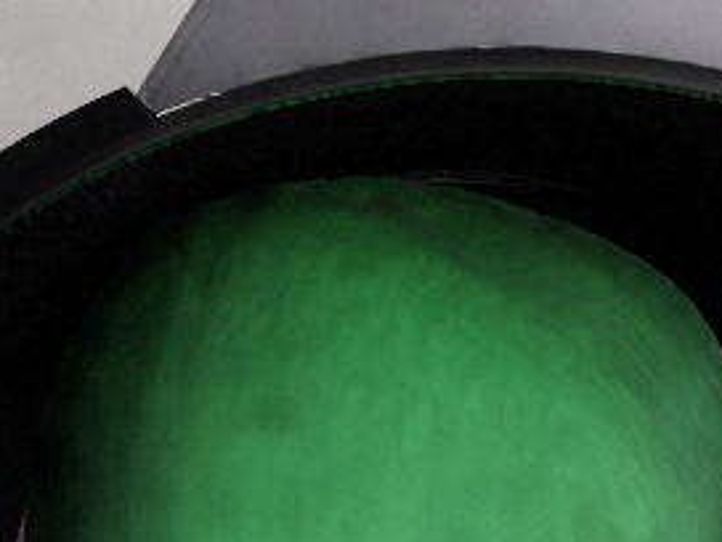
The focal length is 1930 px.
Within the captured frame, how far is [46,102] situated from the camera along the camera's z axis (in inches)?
8.00

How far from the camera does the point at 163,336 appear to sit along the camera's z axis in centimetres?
14.2

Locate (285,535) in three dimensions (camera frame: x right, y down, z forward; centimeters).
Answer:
(-0.5, 1.8, 13.4)

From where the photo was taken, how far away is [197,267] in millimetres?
146

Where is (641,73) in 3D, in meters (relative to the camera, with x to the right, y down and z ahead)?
(0.016, -0.011, 0.113)

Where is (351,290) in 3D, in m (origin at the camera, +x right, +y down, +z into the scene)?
(-0.001, 0.001, 0.141)

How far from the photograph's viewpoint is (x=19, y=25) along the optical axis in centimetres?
20.3

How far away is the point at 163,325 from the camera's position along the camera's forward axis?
5.63 inches

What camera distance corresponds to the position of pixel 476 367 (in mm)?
138

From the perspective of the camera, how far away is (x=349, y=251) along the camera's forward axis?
144 millimetres

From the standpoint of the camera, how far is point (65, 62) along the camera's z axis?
0.667ft

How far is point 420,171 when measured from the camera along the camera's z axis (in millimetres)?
192
